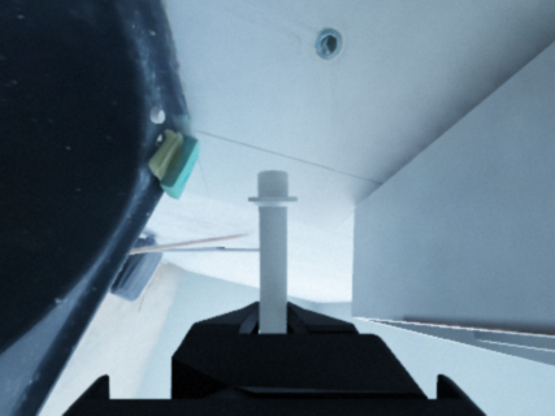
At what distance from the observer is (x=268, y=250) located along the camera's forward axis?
12.5 centimetres

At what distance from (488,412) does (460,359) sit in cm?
24.1

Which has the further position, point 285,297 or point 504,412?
point 504,412

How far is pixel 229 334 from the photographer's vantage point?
0.069 meters

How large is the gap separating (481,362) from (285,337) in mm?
1845

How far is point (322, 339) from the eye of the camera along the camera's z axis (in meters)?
0.069

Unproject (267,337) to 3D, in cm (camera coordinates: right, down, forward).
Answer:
(-0.4, 4.5, 6.9)

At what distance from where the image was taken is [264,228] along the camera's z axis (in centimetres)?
12.6

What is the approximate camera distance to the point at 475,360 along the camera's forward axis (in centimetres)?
124.6

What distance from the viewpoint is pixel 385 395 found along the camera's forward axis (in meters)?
0.050

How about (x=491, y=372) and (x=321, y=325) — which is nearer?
(x=321, y=325)

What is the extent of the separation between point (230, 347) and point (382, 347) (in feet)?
0.158

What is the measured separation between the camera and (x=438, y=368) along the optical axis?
143.6 centimetres

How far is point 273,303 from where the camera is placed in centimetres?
12.6

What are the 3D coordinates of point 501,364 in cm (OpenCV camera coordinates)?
(118.8, 84.8, 112.9)

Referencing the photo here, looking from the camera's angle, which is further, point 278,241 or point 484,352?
point 484,352

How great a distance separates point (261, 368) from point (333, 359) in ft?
0.071
